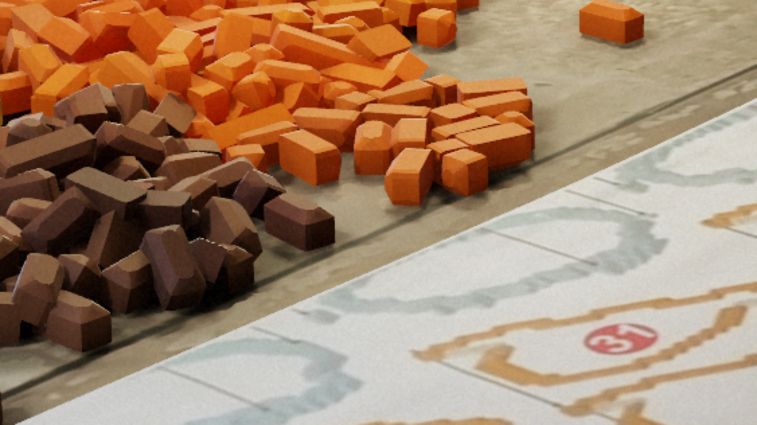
Q1. Tell me how far it is between the orange brick @ (x=409, y=183) and the brown block @ (x=312, y=230).
A1. Approx. 29 mm

Q2. How big is the brown block @ (x=312, y=230) along its longest side?
A2. Approx. 16 mm

Q3. So how far away from us is the orange brick @ (x=409, y=183) in this picture?
A3. Approx. 546 mm

